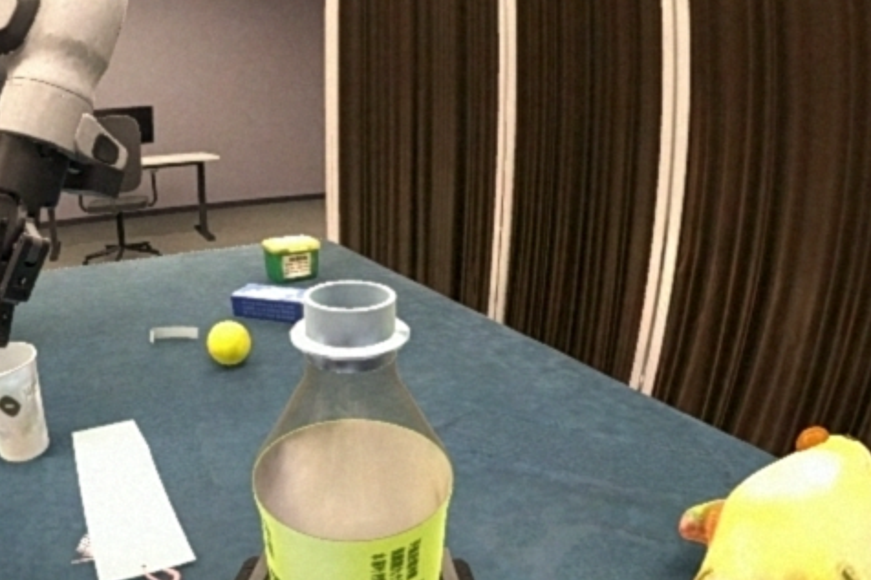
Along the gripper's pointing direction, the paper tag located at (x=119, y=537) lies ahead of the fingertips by 13.6 cm.
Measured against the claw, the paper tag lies left.
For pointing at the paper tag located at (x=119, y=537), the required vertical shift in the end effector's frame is down.
